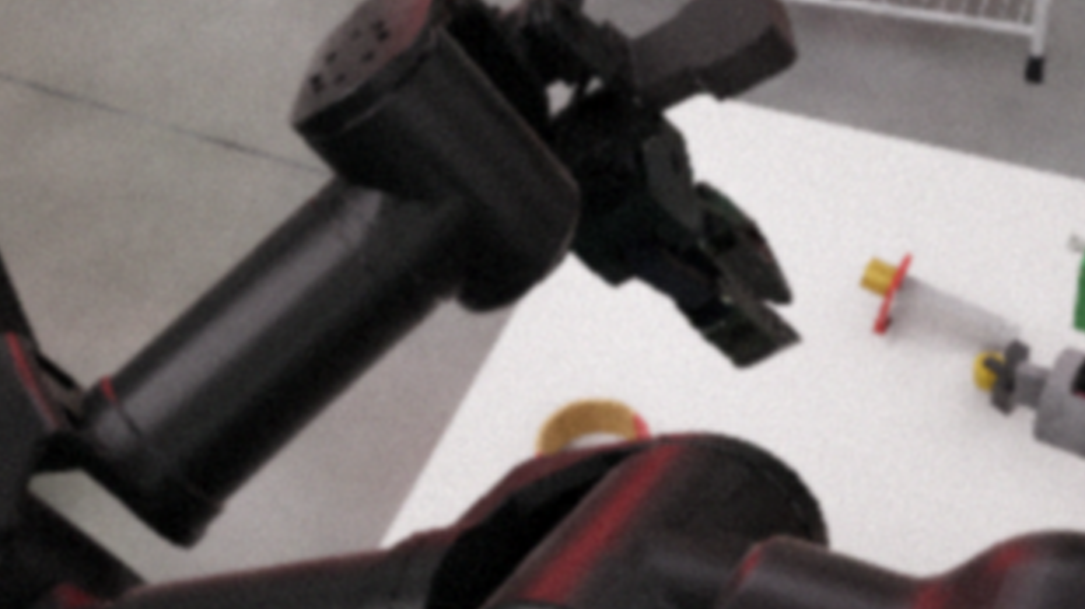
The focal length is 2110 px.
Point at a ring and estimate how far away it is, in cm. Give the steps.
Location: (610, 414)
Edges: (539, 431), (640, 413)
Span in the image = √((640 - 539)² + (431 - 413)²) = 103 px
Physical span ≈ 6.7 cm
Distance from the camera = focal length × physical span / span in the image = 2110 × 6.7 / 103 = 137.3 cm
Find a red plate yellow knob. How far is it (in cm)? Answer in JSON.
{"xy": [988, 323], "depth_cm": 142.5}
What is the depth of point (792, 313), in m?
1.469
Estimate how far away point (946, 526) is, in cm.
133.7
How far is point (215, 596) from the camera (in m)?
0.774
